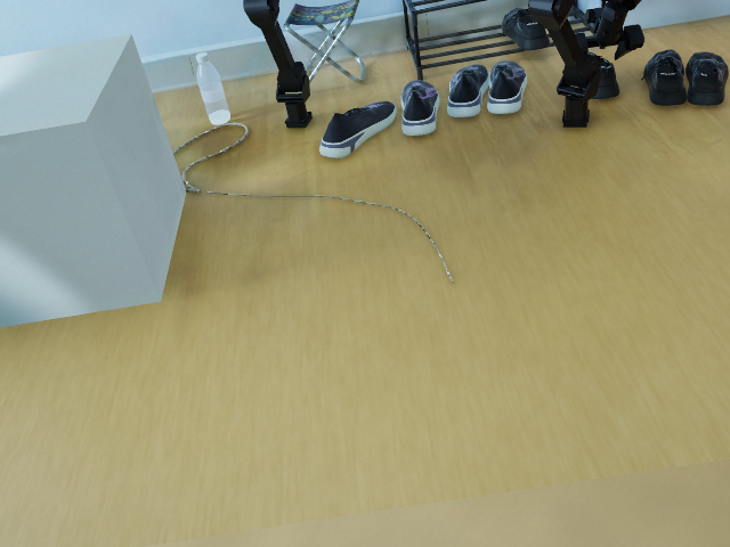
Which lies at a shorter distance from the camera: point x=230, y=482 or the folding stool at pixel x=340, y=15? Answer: Point x=230, y=482.
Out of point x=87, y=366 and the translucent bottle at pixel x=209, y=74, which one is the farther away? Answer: The translucent bottle at pixel x=209, y=74.
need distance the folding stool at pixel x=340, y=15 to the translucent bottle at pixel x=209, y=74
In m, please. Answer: Roughly 0.43 m.
